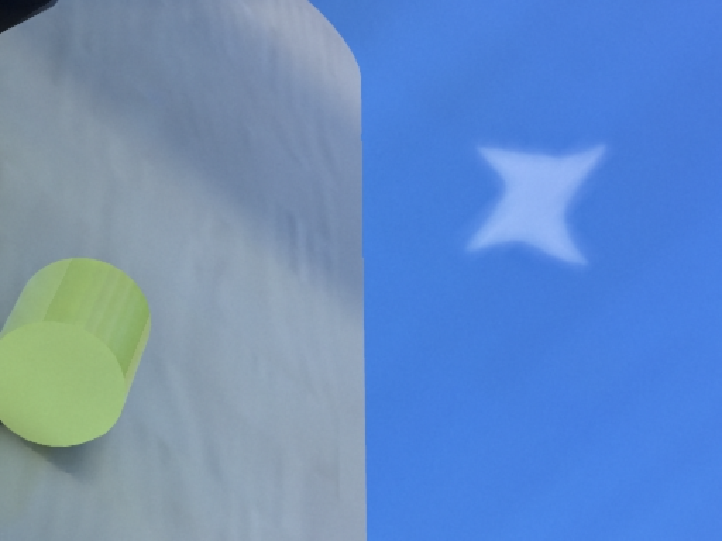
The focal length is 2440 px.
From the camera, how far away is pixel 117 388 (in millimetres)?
491

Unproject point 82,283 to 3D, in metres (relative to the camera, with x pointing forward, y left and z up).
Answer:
(0.502, 0.057, -0.003)

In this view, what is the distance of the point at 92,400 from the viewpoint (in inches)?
19.38

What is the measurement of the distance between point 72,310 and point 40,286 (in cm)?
1.6

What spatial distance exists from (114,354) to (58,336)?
1.2 centimetres

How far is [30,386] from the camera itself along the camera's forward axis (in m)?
0.492

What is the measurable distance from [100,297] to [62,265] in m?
0.016

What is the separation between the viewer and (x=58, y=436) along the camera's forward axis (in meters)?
0.496

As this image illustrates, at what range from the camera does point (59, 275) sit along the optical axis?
1.659ft

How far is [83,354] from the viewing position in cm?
48.8

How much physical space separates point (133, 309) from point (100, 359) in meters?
0.022

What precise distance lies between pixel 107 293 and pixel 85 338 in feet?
0.061

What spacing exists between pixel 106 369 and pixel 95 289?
0.021 meters

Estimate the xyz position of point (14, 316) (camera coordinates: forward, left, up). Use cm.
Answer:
(49.6, 7.0, -0.9)

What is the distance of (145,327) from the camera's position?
1.681 feet

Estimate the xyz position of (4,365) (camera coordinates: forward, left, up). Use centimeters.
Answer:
(49.0, 7.1, -1.9)

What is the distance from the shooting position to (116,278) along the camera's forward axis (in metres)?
0.510

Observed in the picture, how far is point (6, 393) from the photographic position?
493 millimetres

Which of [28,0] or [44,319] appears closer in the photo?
[28,0]

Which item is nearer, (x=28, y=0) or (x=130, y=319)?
(x=28, y=0)
